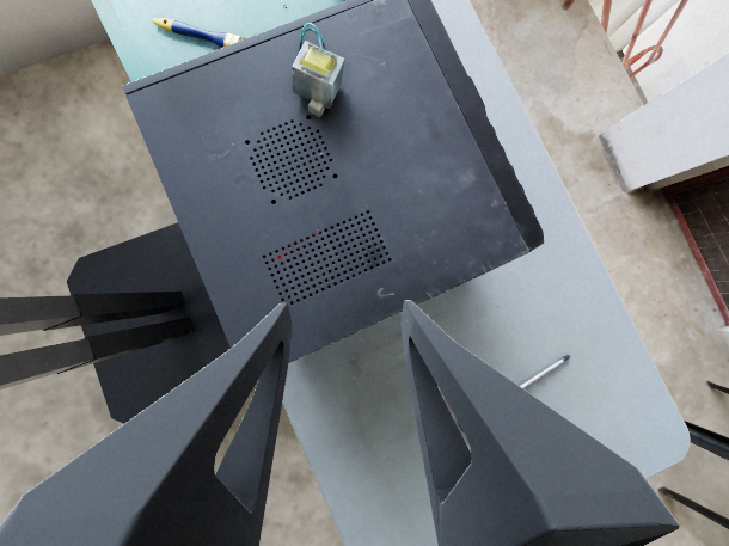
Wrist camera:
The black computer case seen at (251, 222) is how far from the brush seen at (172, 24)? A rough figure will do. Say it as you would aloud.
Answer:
Eighteen inches.
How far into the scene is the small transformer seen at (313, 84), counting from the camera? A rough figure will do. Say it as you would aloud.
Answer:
Ten inches.
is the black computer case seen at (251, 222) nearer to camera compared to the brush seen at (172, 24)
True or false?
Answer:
True.
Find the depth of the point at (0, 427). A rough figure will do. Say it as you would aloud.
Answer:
Forty-one inches.
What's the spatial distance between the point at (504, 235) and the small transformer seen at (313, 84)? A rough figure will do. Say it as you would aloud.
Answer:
Ten inches.
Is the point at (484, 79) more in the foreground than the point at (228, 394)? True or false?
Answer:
False.
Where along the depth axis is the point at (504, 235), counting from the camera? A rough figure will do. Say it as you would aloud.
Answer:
Eleven inches.
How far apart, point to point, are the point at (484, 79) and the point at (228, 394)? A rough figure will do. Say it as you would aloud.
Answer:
Twenty-five inches.
